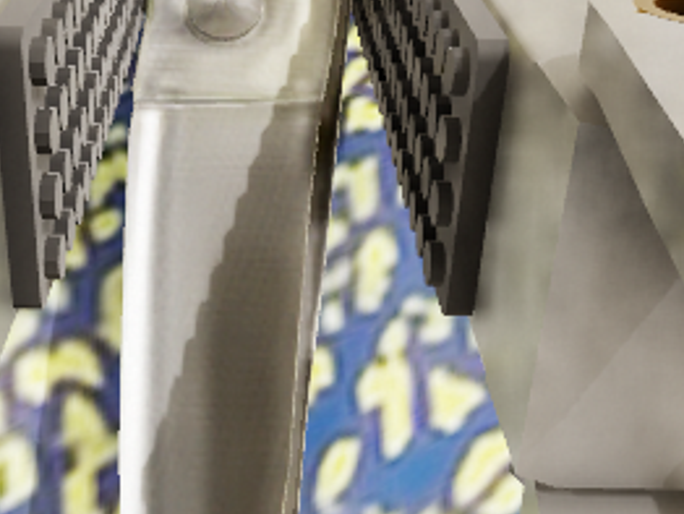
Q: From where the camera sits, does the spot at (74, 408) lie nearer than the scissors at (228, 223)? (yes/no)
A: No.
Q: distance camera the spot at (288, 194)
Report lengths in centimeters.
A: 11.6 cm.
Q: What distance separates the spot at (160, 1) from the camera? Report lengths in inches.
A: 4.7 in.
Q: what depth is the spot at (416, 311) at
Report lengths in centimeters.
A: 14.5 cm.
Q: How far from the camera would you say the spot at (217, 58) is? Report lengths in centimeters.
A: 11.8 cm.
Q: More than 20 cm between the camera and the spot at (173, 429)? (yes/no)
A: No.
